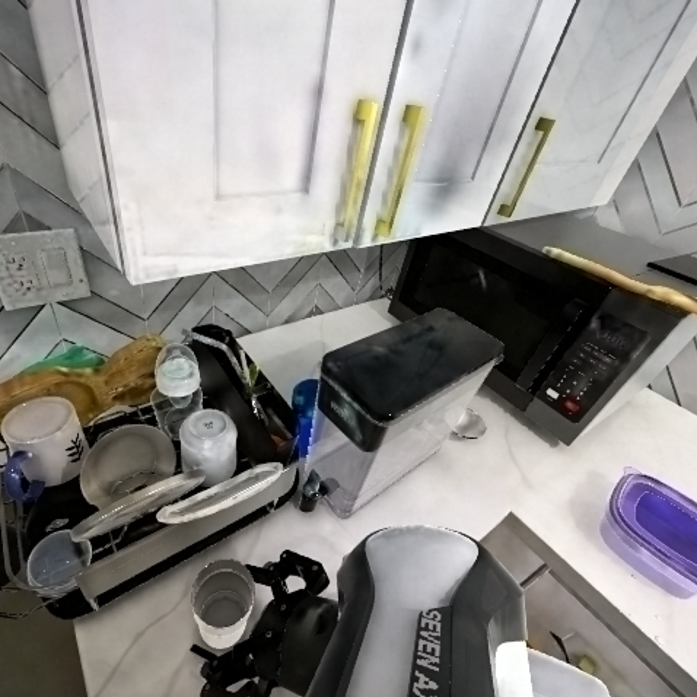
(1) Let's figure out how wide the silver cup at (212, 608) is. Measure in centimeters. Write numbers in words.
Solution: seven centimetres
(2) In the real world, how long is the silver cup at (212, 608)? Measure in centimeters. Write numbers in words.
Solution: ten centimetres
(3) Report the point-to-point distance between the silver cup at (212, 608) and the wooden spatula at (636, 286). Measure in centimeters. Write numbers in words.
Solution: eighty centimetres
